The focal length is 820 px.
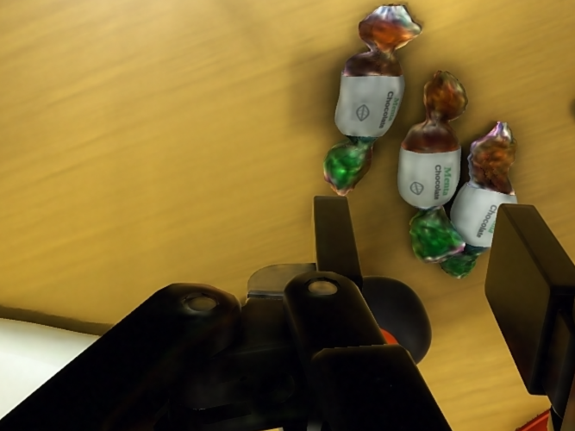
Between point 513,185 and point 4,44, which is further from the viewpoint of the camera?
point 513,185

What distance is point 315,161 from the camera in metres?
0.290

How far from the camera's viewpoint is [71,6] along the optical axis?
0.268 m

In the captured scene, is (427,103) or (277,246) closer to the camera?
(427,103)

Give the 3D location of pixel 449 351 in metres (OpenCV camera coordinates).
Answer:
(0.064, 0.054, 0.324)

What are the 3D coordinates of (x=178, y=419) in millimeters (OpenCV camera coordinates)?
(-16, 31, 122)

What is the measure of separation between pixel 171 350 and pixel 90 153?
19.3 centimetres

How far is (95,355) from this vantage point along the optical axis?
105mm

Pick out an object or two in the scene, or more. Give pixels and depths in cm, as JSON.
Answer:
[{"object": "candy", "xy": [373, 78], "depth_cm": 26.2}]

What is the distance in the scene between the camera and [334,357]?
100 millimetres

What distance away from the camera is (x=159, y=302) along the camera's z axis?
0.388 feet

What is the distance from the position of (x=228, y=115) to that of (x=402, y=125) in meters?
0.061

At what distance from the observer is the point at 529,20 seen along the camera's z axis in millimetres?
270

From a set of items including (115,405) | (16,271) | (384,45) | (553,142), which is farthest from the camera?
(16,271)

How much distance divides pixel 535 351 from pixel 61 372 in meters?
0.081

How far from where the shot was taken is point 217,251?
1.000 feet

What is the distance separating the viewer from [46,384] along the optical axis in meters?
0.099

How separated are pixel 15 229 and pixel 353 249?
193 millimetres
